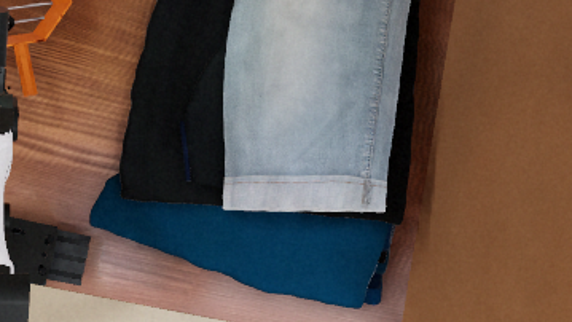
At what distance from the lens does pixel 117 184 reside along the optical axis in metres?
1.289

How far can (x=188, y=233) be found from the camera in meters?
1.298

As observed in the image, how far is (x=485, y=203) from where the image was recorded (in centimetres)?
124.8

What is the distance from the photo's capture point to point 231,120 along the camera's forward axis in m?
1.292

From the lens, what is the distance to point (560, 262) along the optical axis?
106.9 centimetres

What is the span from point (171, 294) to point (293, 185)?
0.674 feet

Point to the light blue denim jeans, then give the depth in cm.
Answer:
(335,90), 129.8 cm

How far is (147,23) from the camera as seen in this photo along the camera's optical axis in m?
1.327

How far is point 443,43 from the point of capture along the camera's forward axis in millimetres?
1452

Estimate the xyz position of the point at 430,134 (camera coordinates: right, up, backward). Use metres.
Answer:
(0.196, 0.035, -1.432)

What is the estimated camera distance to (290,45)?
130.3cm

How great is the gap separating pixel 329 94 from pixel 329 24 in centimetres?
9.0

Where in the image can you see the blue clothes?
(292, 254)

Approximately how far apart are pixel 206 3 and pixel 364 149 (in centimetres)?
27.3

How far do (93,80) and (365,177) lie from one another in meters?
0.356

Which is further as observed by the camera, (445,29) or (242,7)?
(445,29)

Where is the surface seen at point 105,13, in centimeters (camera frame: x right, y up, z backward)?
(-22.5, 18.4, -131.1)
